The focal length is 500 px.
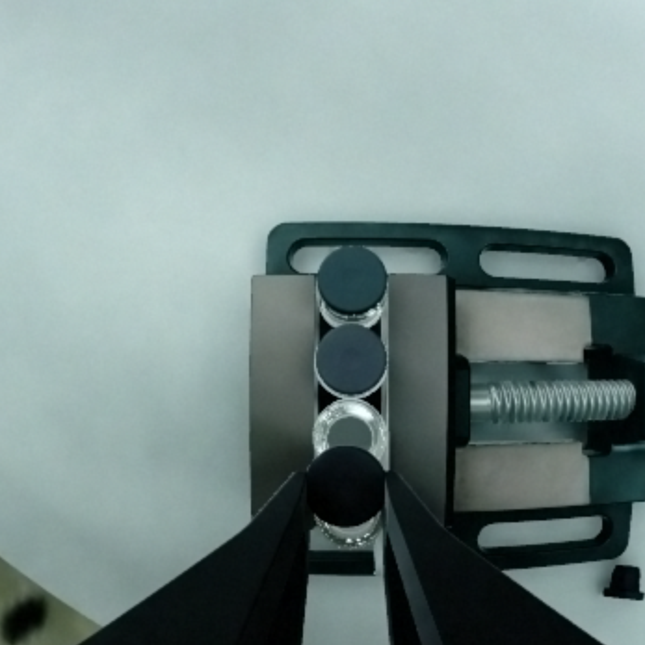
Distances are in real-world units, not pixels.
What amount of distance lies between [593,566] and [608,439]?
2.44 inches

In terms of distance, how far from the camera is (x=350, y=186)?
0.20 m

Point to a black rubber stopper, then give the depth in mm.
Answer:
(342, 469), 106 mm

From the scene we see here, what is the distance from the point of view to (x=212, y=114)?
206 millimetres

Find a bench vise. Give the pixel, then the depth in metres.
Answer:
(437, 383), 0.142 metres

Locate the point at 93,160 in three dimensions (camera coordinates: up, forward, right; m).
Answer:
(0.077, 0.208, -0.106)

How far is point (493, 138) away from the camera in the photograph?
19.7 centimetres

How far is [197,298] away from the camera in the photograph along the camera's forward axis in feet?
0.64

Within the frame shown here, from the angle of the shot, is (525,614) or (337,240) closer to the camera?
(525,614)

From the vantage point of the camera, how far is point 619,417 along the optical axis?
14.4 cm

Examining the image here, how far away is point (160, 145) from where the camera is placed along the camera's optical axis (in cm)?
20.6

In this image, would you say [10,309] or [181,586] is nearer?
[181,586]

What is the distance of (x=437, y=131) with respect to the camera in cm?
19.9

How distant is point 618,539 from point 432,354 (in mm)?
118

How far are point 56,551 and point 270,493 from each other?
126 millimetres

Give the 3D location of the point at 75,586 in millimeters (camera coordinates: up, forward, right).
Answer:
(-115, 184, -114)

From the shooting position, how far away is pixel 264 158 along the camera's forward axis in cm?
20.2

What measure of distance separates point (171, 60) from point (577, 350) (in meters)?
0.22

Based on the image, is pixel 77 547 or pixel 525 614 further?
pixel 77 547
